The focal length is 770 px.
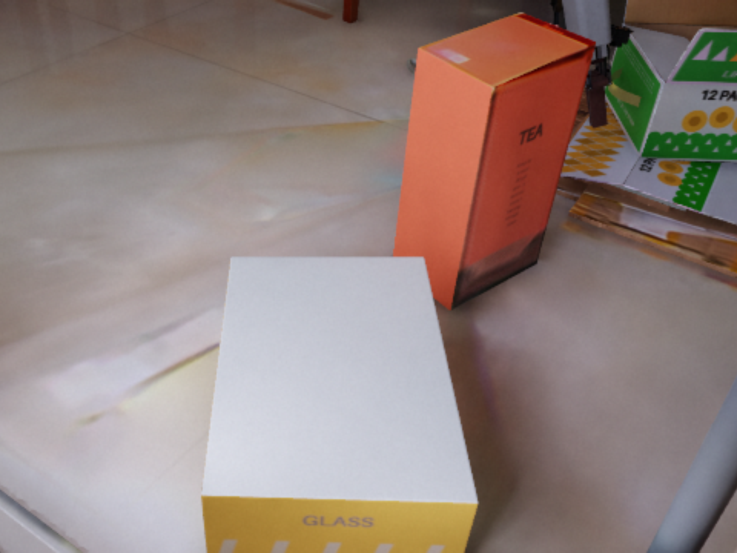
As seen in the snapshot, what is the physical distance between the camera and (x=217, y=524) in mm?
593

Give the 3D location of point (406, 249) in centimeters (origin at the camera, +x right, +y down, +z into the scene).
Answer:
(4.6, -3.3, 95.6)

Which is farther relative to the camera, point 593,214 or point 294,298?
point 593,214

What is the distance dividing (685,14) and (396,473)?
956 millimetres

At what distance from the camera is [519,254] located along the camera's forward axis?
969 mm

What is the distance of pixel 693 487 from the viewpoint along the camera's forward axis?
433 mm

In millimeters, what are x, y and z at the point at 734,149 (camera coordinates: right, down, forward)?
(524, -181, 1134)

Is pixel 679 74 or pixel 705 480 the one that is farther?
pixel 679 74

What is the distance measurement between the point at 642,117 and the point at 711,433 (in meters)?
0.814

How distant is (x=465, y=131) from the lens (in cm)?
79.9

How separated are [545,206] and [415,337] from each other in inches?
12.54

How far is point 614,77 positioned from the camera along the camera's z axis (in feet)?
3.966

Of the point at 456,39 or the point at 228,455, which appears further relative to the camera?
the point at 456,39

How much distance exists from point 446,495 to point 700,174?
2.440ft

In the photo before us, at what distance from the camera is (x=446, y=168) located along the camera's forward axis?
84.4 cm

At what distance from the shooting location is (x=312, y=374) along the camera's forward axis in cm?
67.4

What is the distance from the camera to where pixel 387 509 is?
0.585m
